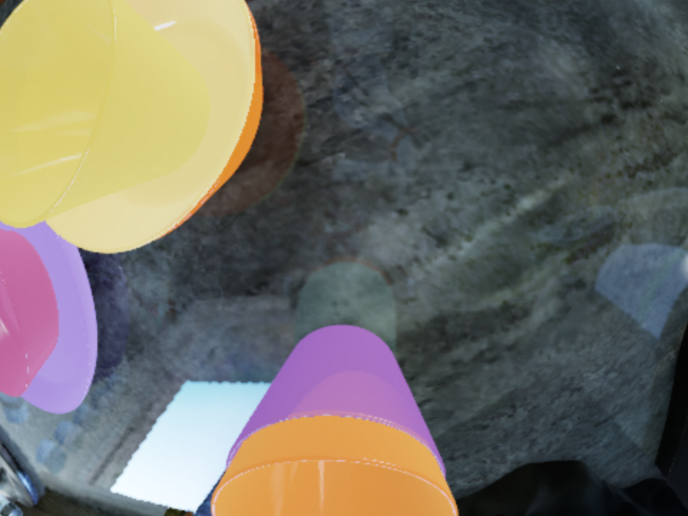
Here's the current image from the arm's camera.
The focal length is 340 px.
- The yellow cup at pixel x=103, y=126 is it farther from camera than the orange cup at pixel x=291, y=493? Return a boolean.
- False
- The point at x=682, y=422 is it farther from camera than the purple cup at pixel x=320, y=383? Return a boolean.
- True
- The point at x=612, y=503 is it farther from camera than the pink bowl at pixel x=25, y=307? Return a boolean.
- True
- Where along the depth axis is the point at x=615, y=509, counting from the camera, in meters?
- 0.192 m
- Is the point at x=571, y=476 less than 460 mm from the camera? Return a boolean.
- True
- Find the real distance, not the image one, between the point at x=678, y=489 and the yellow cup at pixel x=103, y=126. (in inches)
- 18.5 in
